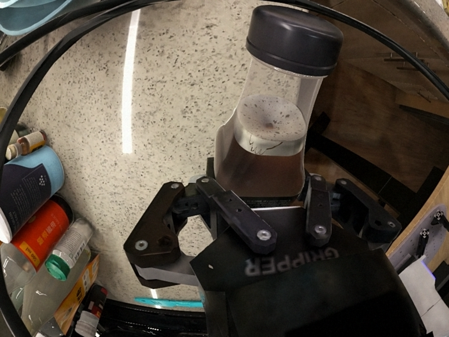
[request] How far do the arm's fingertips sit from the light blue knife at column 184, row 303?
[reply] About 396 mm.
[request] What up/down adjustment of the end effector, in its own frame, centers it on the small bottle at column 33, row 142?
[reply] 25 mm up.
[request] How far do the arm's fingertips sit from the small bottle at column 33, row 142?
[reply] About 298 mm.
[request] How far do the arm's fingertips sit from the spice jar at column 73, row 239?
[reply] About 286 mm.
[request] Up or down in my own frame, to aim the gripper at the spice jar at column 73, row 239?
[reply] Down.
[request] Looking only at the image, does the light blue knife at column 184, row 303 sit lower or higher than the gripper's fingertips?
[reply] Lower.
